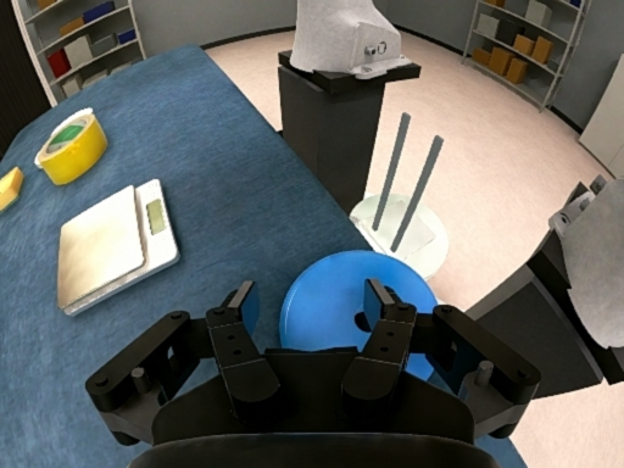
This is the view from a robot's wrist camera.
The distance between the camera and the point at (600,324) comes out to 12.1 cm.
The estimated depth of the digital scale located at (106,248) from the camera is 18.0 cm.
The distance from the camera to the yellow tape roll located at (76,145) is 23.9 cm.
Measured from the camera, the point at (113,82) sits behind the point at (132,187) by 26.2 cm.
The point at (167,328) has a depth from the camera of 9.0 cm.
